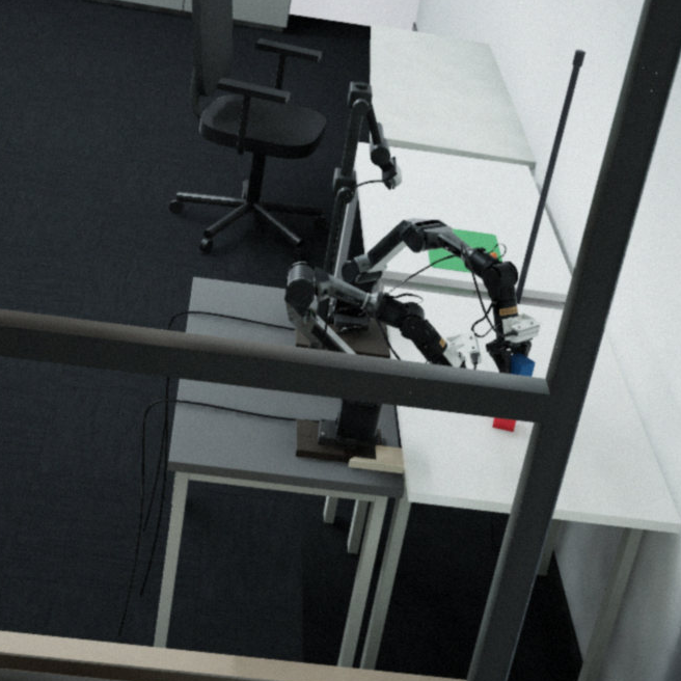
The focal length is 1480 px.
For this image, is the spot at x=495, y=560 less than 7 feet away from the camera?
no

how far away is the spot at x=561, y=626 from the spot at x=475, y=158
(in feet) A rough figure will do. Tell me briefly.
6 feet or so.

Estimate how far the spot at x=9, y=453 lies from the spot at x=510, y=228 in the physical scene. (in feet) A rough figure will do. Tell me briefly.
About 5 feet, straight-line.

